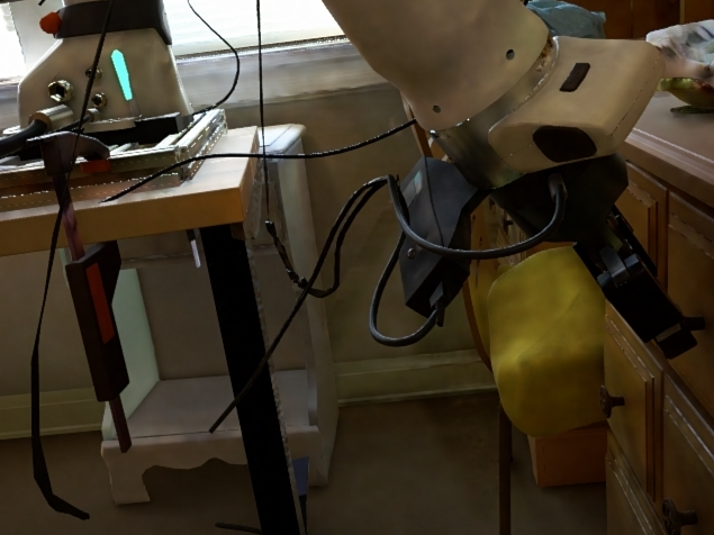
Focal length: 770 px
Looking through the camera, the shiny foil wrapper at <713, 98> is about six hundred thirty millimetres away.
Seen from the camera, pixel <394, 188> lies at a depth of four hundred eighty-seven millimetres.
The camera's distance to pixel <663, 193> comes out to five hundred eighty-six millimetres.
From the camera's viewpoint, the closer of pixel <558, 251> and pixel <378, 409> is pixel <558, 251>.
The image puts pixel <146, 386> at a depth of one thousand seven hundred sixty-three millimetres.
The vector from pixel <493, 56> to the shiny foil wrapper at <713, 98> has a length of three hundred thirty-one millimetres.
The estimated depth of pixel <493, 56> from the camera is three hundred ninety millimetres.
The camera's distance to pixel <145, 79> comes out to eight hundred ninety-nine millimetres.
